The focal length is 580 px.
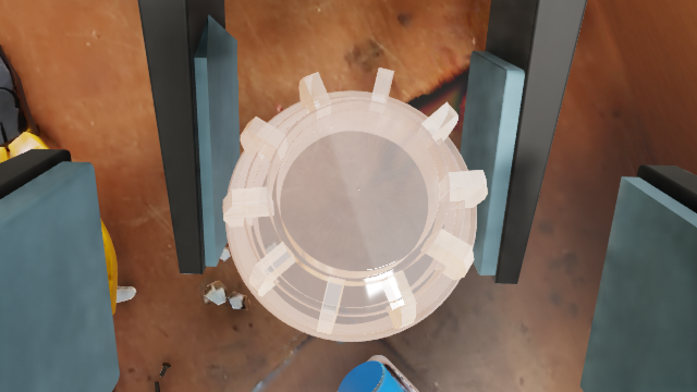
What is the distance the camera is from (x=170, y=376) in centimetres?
23.5

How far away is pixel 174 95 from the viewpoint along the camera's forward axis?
0.094 metres

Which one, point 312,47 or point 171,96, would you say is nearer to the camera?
point 171,96

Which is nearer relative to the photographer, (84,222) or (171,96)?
(84,222)

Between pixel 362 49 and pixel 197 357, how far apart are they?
14.9 cm

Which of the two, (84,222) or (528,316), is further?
(528,316)

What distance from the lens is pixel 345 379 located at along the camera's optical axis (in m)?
0.206

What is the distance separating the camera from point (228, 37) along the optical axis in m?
0.112

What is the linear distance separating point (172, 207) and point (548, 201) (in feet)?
0.617

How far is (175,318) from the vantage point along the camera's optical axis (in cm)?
23.8

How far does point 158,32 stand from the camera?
3.57 inches

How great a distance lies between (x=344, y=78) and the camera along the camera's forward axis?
0.830ft

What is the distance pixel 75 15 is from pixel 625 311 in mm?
260

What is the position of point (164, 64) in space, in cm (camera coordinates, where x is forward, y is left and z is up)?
(9.3, 3.0, 2.1)

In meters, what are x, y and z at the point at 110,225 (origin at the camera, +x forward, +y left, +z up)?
(0.242, 0.100, -0.013)

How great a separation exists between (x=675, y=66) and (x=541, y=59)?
205mm

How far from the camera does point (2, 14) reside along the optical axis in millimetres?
252
